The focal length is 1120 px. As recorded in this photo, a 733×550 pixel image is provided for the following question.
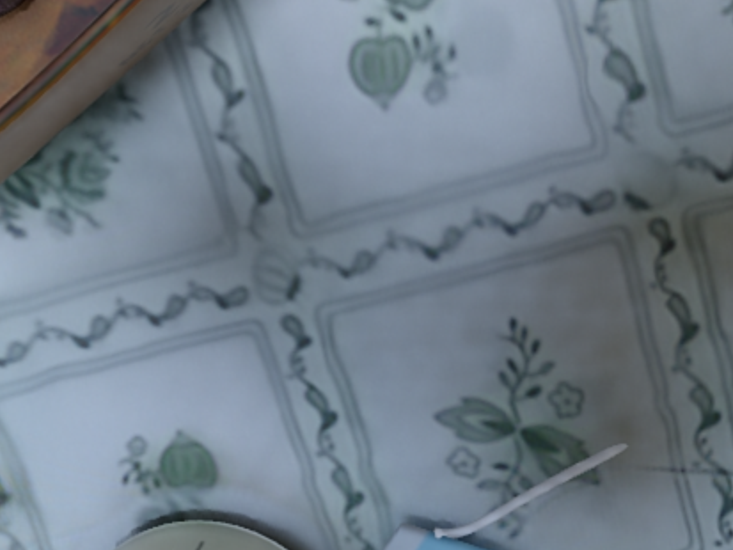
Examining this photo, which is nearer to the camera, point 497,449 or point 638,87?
point 638,87

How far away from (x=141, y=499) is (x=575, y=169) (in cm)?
13.4

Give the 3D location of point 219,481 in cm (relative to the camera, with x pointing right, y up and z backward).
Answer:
(-3.6, -5.1, -27.9)

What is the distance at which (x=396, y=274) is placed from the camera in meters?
0.257

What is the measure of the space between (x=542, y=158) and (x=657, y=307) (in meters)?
0.044

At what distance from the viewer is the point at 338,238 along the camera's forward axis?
10.21 inches

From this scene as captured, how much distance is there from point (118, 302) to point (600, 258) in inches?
4.46

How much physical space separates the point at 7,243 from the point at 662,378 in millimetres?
157

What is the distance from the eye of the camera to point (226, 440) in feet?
0.902

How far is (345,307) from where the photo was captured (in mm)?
261

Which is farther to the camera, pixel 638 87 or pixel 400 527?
pixel 400 527

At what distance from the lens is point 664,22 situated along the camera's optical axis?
0.799 ft

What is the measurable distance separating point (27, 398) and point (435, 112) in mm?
120

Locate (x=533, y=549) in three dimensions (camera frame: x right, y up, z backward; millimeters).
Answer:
(41, -67, -274)

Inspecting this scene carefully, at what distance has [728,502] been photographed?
26.7cm

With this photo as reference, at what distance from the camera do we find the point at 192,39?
0.254 m

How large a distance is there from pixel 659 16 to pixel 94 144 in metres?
0.131

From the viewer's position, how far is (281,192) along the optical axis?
25.9 cm

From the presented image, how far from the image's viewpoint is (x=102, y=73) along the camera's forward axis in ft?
0.764

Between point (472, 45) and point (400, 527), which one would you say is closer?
point (472, 45)

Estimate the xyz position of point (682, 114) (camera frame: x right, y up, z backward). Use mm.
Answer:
(70, 35, -246)
